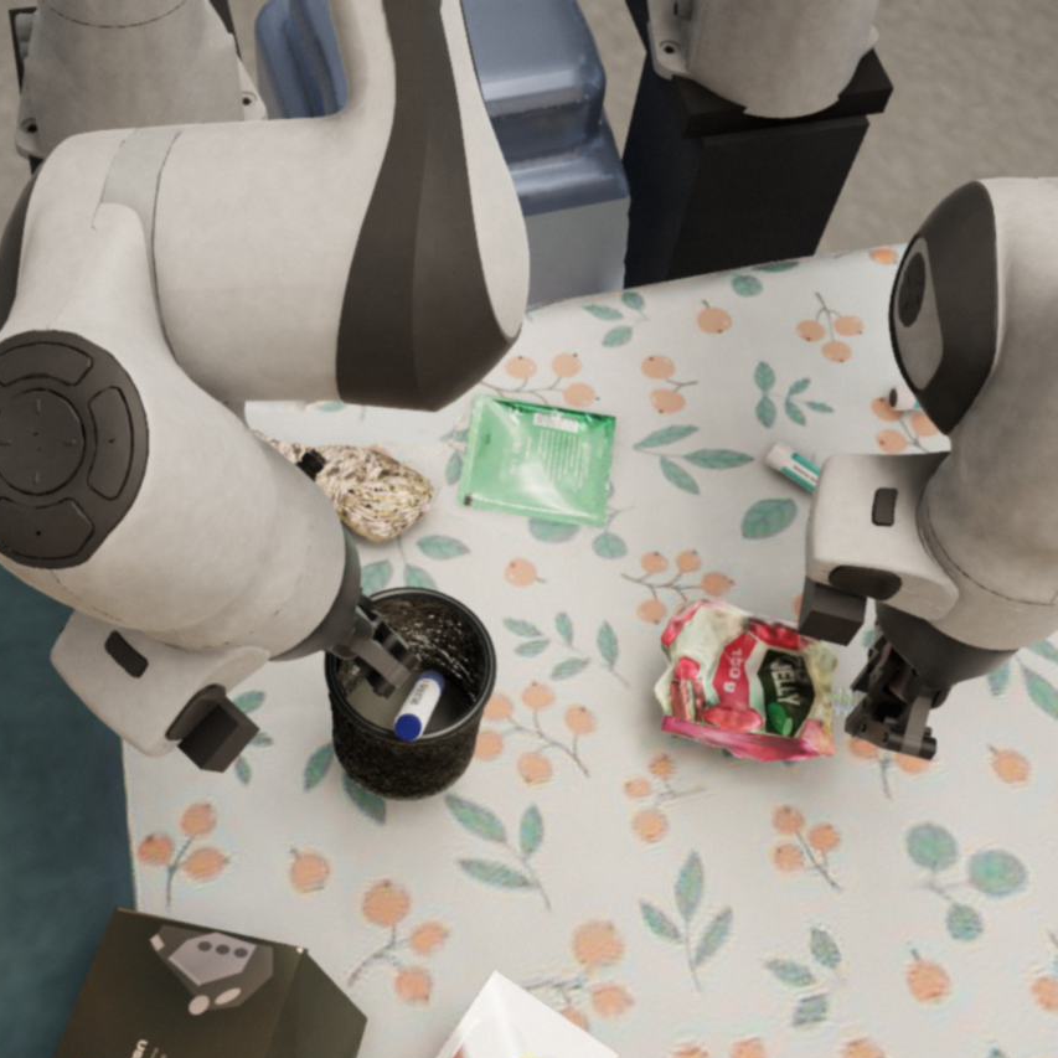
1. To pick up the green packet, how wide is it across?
100 mm
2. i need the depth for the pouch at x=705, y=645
822 mm
